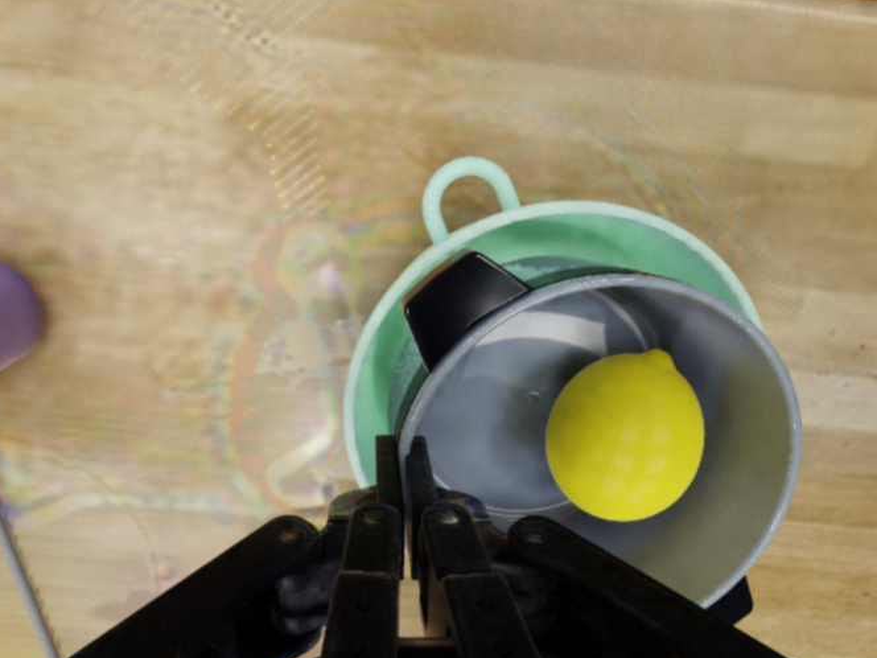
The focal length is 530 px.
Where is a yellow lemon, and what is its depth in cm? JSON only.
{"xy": [641, 423], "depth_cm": 16.8}
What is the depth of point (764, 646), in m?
0.088
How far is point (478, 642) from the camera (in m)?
0.085
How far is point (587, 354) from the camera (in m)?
0.211
